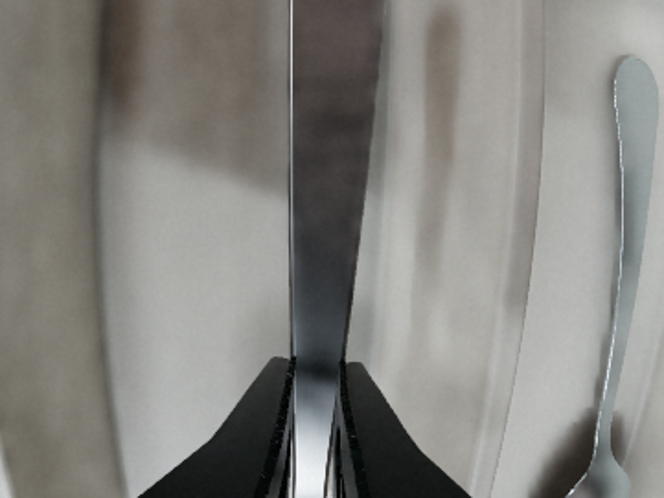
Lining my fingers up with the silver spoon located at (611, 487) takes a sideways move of 3.8 inches to the right.
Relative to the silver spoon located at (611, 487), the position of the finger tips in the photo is higher.
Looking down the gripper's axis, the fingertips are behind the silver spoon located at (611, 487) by 0.6 inches.
